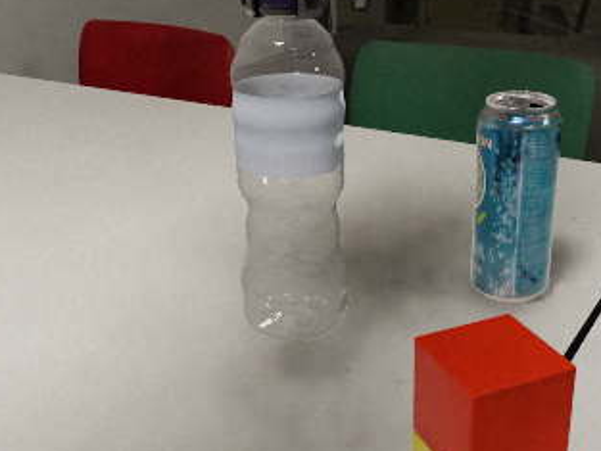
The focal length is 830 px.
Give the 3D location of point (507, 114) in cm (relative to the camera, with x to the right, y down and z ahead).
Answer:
(15.8, -8.5, 62.4)

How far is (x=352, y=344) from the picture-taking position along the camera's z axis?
0.64 m

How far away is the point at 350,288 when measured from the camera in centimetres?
72.2

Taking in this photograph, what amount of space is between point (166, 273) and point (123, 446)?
24.9 cm

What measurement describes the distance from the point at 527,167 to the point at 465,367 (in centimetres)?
33.0

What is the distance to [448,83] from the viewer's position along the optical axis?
4.947 ft

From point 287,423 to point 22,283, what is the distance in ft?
1.08

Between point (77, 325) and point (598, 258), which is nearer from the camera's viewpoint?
point (77, 325)

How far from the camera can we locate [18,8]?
2040 mm

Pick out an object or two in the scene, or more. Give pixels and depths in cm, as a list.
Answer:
- red cube (482, 419): 32.3 cm
- blue can (521, 119): 62.0 cm
- clear plastic bottle (306, 94): 50.3 cm

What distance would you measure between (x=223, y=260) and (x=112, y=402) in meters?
0.23

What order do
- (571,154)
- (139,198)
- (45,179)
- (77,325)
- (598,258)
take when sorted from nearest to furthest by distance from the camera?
1. (77,325)
2. (598,258)
3. (139,198)
4. (45,179)
5. (571,154)

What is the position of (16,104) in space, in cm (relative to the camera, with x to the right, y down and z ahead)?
(-45.3, -19.3, 135.5)

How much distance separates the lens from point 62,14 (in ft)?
7.06

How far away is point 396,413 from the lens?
0.55 metres

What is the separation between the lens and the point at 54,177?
3.357 feet

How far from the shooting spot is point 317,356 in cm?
62.5
